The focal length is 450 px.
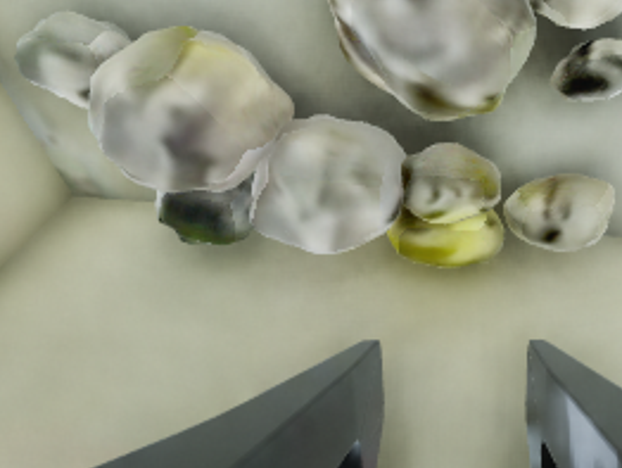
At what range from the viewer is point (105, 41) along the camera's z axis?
0.11m

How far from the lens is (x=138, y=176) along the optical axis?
0.352 ft

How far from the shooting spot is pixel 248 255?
0.13 m

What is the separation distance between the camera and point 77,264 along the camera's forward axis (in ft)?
0.46

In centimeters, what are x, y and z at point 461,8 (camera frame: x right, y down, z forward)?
(2.4, -3.6, 6.3)

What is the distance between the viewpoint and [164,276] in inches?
5.14

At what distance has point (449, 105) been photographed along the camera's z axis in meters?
0.08

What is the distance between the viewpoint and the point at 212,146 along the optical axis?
3.81 inches

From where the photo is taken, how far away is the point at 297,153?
96 mm

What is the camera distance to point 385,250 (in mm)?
122
